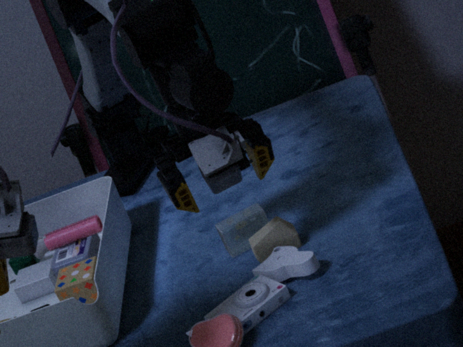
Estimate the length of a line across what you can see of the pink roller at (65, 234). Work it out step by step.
Actual span ≈ 2.7 cm
Edge pixels: (62, 227), (70, 243)
Apparent span = √((70 − 62)² + (243 − 227)²) = 18 px
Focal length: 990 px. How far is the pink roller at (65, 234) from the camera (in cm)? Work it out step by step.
Distance = focal length × actual span ÷ apparent span = 990 × 2.7 ÷ 18 = 148.5 cm
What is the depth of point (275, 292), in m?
1.181
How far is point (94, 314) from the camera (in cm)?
122.2
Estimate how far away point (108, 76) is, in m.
1.525
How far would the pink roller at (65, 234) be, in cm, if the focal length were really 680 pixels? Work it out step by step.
Distance = focal length × actual span ÷ apparent span = 680 × 2.7 ÷ 18 = 102.0 cm
